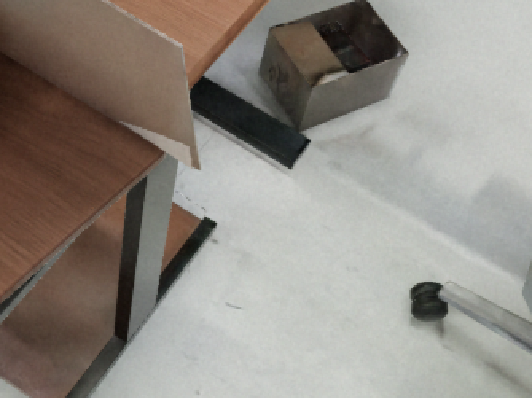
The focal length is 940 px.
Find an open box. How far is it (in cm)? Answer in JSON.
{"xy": [311, 96], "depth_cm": 176.3}
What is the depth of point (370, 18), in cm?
191.8
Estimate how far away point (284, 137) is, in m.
1.799
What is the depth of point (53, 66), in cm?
99.4
